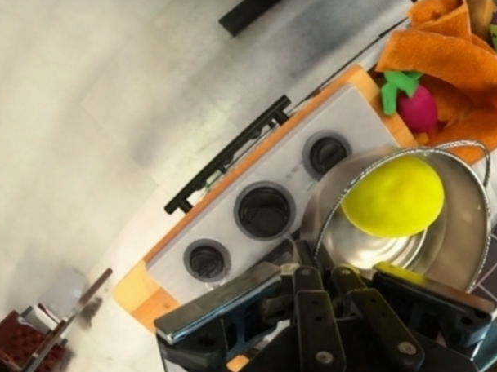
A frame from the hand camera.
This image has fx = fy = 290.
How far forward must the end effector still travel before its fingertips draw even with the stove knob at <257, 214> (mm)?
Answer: About 85 millimetres.
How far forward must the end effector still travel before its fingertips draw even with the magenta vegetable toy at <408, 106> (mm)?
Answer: About 129 millimetres.
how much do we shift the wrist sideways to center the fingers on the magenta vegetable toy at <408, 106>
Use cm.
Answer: 13.1 centimetres right.
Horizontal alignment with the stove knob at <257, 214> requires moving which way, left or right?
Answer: Left.
